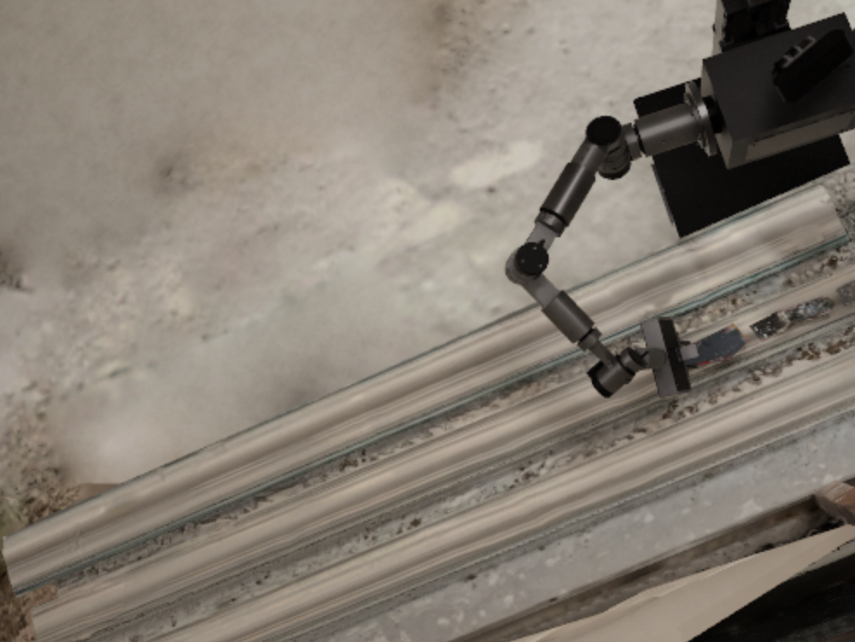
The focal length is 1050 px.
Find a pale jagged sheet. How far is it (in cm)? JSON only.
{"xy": [727, 585], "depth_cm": 155.4}
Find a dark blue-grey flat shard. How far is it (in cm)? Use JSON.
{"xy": [710, 352], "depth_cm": 228.9}
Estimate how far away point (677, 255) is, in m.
2.382
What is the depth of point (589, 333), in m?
2.033
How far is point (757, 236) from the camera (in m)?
2.355
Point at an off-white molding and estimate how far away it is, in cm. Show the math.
Position in the image: (167, 571)
Edges: (337, 476), (361, 531)
Size in the image = sqrt((361 - 337)^2 + (531 - 476)^2) = 60 px
Actual size: about 13.4 cm
Distance = focal length * actual size / size in the image = 1050 * 13.4 / 60 = 234.5 cm
